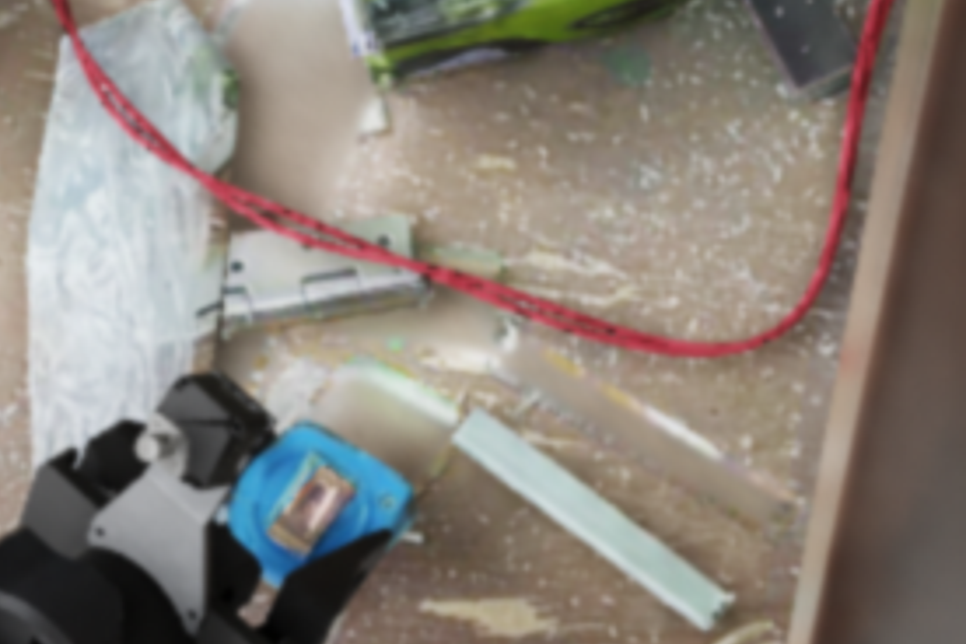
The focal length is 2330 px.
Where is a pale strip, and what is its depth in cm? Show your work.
Pixel: (495, 453)
Edges: (466, 423), (720, 614)
Size in the image = √((720 - 466)² + (614 - 423)²) = 318 px
Real size ≈ 11.1 cm
Distance = focal length · real size / size in the image = 2330 · 11.1 / 318 = 81.3 cm
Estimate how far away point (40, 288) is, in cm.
85.6
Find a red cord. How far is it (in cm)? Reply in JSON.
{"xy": [862, 71], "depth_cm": 83.1}
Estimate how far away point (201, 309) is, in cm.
84.6
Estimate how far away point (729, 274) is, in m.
0.830
